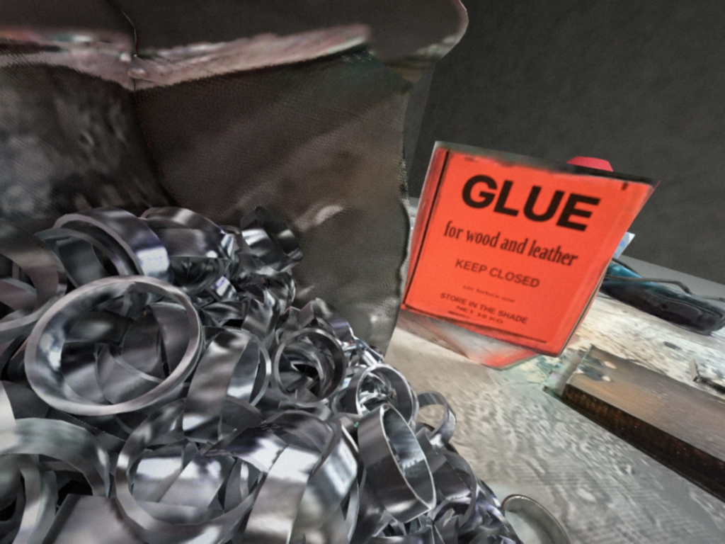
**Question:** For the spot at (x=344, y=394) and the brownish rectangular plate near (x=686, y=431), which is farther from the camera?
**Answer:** The brownish rectangular plate near (x=686, y=431), it's more distant.

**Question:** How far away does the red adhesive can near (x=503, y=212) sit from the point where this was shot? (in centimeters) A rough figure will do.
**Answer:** It's roughly 33 cm from the lens.

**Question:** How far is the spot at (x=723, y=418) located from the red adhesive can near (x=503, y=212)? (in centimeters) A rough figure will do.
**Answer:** I'd say 28 cm.

